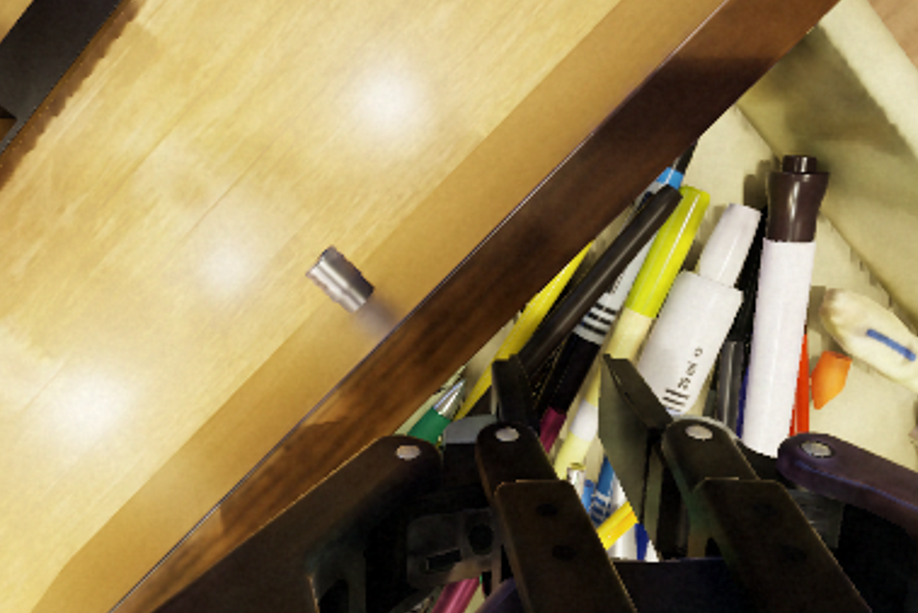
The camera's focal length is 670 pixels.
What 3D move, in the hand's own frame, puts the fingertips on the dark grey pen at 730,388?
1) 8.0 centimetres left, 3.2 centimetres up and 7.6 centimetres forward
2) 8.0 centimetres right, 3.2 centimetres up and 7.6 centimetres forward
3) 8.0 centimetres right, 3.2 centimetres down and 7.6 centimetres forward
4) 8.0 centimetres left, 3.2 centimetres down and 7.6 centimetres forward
3

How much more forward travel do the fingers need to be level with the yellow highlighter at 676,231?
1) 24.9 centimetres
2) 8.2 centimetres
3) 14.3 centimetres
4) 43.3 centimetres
2

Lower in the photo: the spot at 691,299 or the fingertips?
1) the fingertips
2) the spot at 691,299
1

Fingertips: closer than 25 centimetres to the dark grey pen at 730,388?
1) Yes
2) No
1

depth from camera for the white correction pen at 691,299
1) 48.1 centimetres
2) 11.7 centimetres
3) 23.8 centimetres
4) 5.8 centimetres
3

